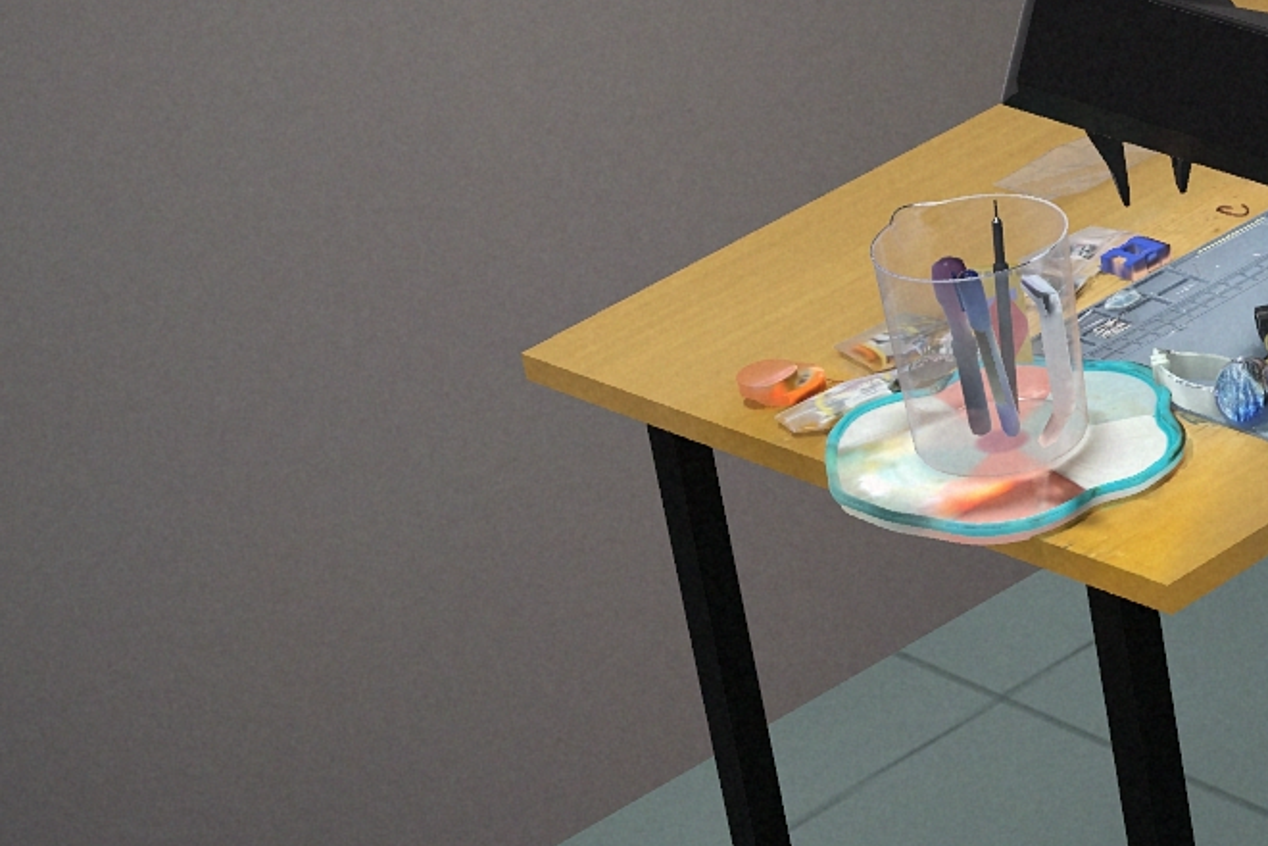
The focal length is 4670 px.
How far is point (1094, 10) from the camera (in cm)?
243.9
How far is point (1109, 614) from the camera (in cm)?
287.9
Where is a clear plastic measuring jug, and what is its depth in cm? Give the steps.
Pixel: (1017, 327)
Endpoints: (964, 196), (994, 476)
Apparent span = sqrt((994 - 964)^2 + (476 - 196)^2) = 282 px
True span ≈ 18.1 cm
Distance = focal length * true span / apparent span = 4670 * 18.1 / 282 = 299.7 cm
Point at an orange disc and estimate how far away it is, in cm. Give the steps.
Pixel: (790, 385)
Endpoints: (737, 382), (825, 382)
Apparent span = 825 - 737 = 88 px
True span ≈ 5.7 cm
Distance = focal length * true span / apparent span = 4670 * 5.7 / 88 = 302.5 cm
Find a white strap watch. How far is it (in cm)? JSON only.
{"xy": [1247, 397], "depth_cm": 286.3}
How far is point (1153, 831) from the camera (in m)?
2.939
